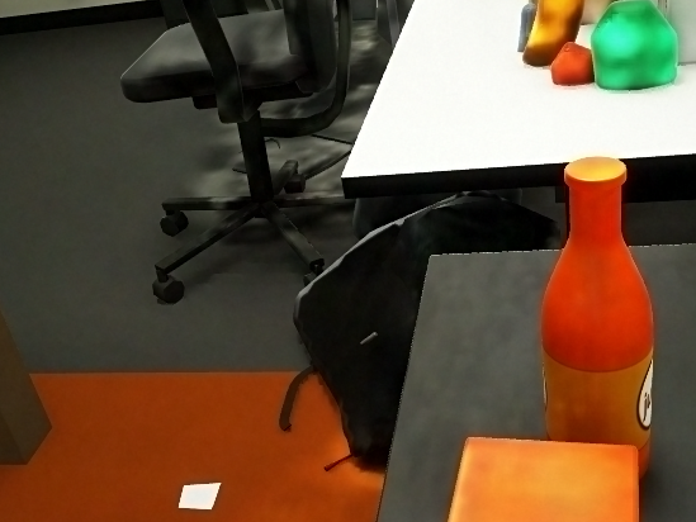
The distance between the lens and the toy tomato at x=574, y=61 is 85 centimeters.
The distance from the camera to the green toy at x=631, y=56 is 81 centimeters.
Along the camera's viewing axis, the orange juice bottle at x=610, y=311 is 23 centimeters out.
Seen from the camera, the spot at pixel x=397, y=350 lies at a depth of 132 centimeters.
